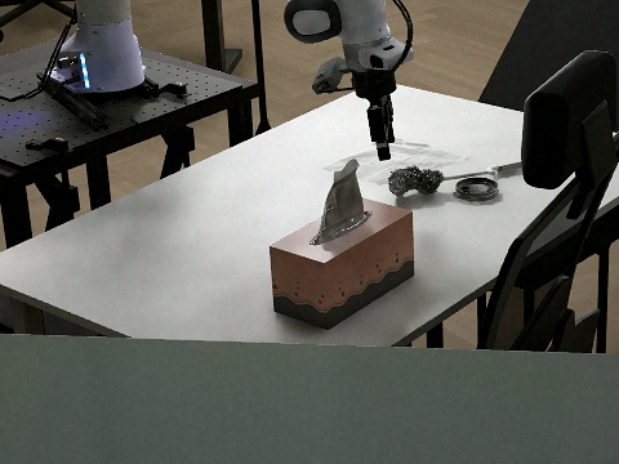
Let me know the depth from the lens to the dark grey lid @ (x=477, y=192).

9.3 feet

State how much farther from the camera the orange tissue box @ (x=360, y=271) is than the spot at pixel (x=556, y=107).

1.0 feet

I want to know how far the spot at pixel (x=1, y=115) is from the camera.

10.2 feet

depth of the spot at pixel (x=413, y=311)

7.9 feet

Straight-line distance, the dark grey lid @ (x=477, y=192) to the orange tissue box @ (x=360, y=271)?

1.6 feet

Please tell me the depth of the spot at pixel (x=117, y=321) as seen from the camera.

8.0 feet

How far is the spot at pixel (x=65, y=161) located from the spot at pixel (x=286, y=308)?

2.3 feet

